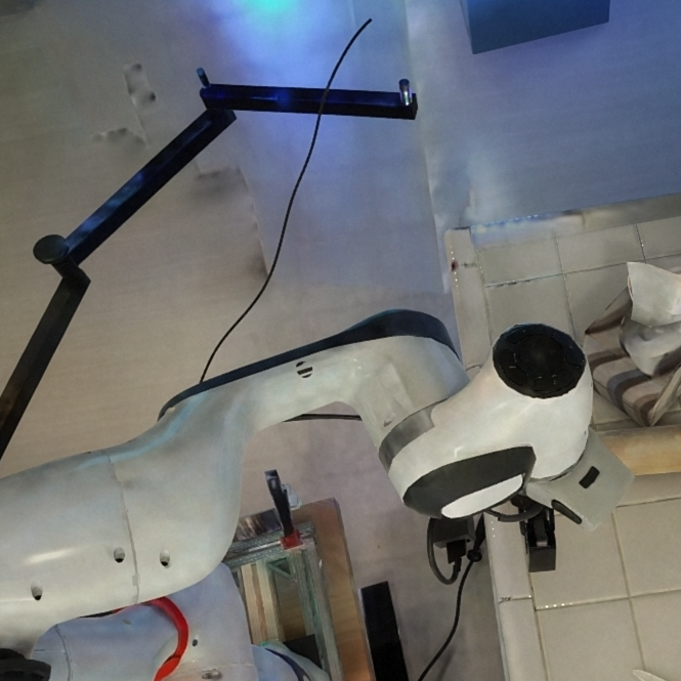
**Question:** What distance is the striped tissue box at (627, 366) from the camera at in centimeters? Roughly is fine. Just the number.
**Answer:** 103

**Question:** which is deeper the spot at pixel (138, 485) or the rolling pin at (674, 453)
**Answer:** rolling pin at (674, 453)

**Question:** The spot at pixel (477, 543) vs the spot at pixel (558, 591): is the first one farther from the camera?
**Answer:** Yes.

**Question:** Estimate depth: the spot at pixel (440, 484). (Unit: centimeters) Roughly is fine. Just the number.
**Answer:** 67

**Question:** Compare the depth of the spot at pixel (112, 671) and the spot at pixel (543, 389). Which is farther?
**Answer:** spot at pixel (112, 671)

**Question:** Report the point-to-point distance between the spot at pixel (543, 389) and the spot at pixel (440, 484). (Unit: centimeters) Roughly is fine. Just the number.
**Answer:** 11

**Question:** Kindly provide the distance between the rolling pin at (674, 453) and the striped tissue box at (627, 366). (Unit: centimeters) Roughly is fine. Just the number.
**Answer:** 12

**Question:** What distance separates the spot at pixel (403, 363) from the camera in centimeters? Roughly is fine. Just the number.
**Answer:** 72

